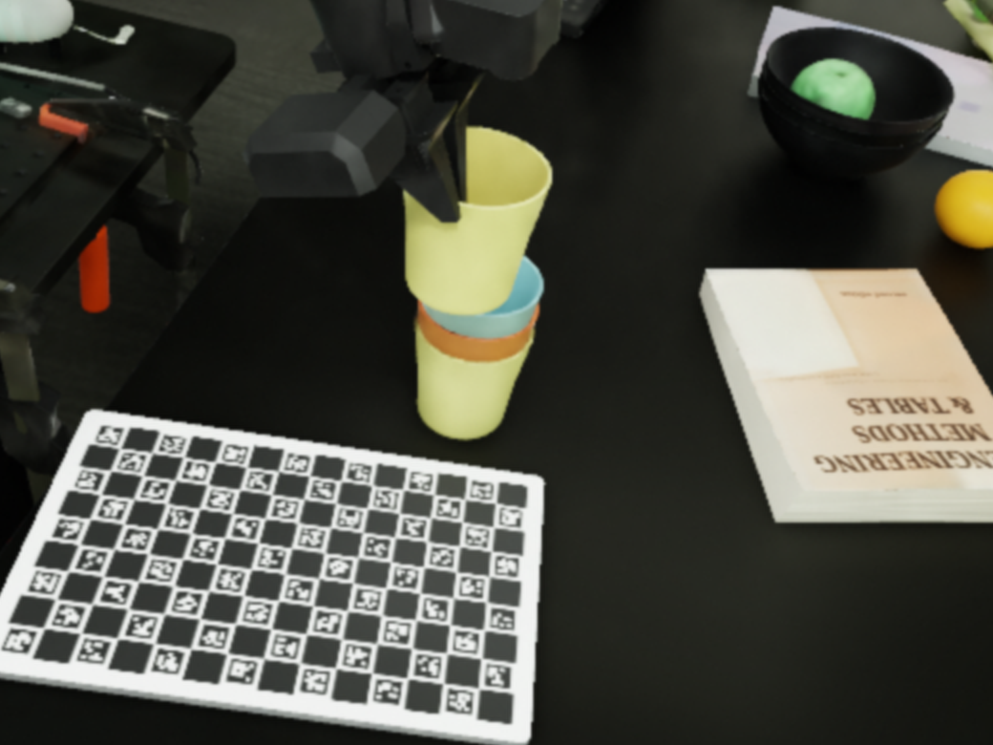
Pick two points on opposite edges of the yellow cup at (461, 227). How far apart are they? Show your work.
Physical span ~ 10.4 cm
Edge pixels: (432, 308), (498, 130)
Span in the image = sqrt((498 - 432)**2 + (308 - 130)**2) = 190 px
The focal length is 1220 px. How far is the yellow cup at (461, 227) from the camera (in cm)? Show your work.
Depth = focal length * physical span / span in the image = 1220 * 10.4 / 190 = 66.8 cm
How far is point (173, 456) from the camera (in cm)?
77.1
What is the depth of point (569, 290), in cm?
97.4
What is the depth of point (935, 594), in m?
0.79
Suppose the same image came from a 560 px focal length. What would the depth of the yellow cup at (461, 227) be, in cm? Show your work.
Depth = focal length * physical span / span in the image = 560 * 10.4 / 190 = 30.7 cm
